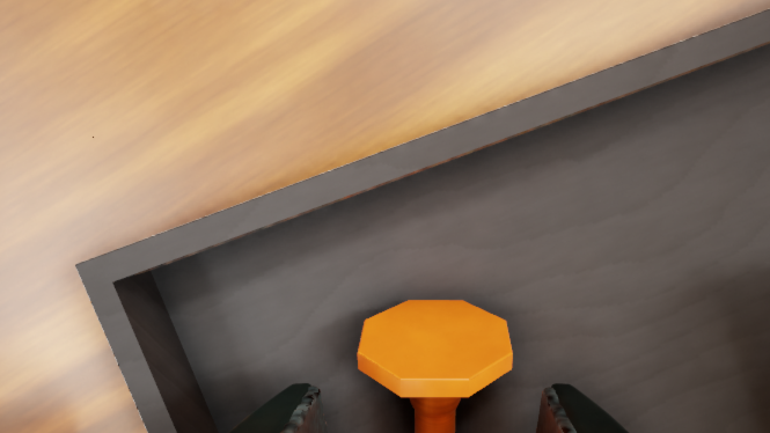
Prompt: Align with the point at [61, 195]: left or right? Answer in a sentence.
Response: Measured against the claw, the point at [61, 195] lies left.

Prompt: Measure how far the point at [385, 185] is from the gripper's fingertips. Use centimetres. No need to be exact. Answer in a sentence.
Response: The gap between the jaw tips and the point at [385, 185] is about 4 cm.

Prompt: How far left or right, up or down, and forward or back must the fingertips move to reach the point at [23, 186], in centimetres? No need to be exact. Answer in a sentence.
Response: I can touch the point at [23, 186] with my fingertips by moving 7 cm to the left, 3 cm up and 3 cm forward.

